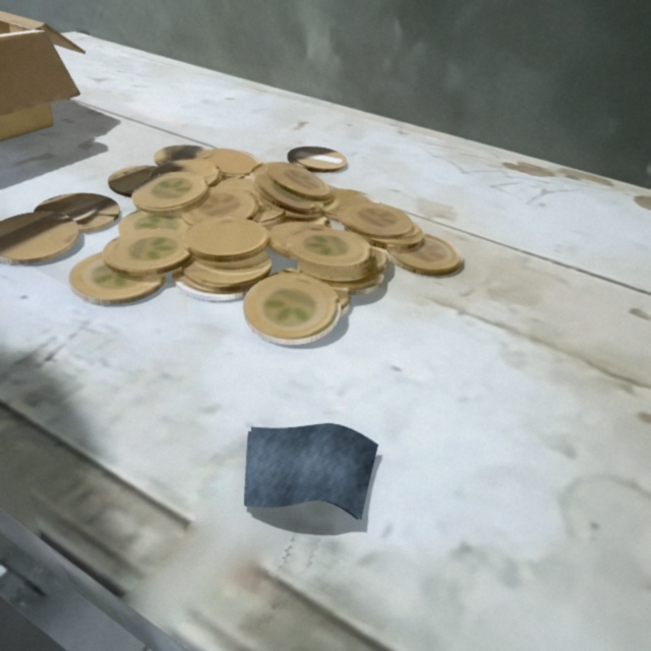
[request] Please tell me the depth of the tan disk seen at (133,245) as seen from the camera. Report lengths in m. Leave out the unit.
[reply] 0.331
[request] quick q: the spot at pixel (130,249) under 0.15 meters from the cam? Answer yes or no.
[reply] no
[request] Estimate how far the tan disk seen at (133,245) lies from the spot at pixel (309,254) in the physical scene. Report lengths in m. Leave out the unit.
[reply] 0.110
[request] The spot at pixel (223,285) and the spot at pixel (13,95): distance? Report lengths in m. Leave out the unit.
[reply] 0.249
